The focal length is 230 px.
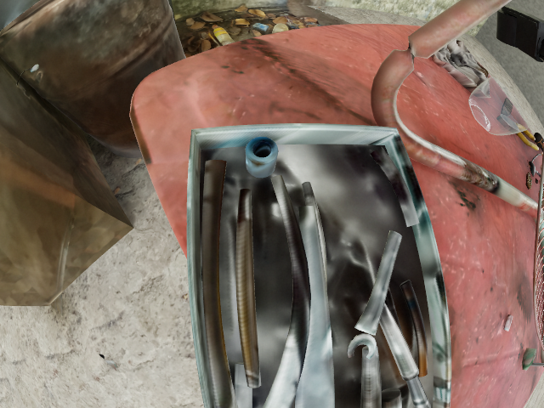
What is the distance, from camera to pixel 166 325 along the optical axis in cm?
67.8

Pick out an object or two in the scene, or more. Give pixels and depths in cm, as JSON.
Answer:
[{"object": "wide wrench", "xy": [320, 396], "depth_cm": 8.9}, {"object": "blue socket", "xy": [262, 162], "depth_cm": 12.7}, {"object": "long dark bar", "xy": [211, 312], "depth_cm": 10.4}, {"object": "clear tapered container", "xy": [503, 120], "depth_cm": 18.6}, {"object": "thin brownish ribbed rod", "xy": [245, 313], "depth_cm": 10.1}, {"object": "curved dark spanner", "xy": [299, 267], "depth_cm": 10.7}]

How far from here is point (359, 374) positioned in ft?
0.358

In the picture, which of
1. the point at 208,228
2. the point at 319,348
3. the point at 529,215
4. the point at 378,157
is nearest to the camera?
the point at 319,348

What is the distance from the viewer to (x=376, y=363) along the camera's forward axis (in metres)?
0.096

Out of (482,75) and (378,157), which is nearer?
(378,157)

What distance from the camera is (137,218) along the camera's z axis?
2.589 ft

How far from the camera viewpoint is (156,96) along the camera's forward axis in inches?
7.96

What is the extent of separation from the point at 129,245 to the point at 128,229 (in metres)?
0.061

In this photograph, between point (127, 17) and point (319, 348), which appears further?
point (127, 17)

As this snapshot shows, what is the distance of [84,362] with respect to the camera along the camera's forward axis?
0.571 meters

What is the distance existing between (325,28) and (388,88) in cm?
19.7

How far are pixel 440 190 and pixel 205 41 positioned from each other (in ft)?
4.670

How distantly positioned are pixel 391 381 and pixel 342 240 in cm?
10.4

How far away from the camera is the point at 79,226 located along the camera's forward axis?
525 millimetres

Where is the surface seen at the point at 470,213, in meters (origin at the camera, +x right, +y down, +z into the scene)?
(0.215, 0.011, 0.190)

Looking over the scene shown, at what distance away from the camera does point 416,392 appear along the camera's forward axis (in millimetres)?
91

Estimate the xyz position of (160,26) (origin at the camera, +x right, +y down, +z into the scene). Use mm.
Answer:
(-314, -498, 473)
